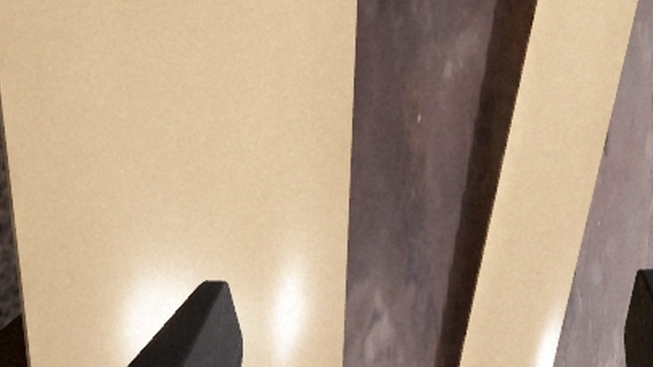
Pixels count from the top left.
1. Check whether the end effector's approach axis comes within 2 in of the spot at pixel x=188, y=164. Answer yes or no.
no
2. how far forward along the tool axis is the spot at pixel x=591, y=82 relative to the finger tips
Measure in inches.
About 10.5 in along the axis.
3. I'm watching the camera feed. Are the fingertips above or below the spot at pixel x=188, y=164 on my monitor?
The fingertips appear below the spot at pixel x=188, y=164 in the camera image.
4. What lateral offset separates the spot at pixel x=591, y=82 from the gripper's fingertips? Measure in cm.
From here, 7.1 cm right.
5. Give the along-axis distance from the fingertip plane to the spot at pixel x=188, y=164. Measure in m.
Close to 0.076 m.
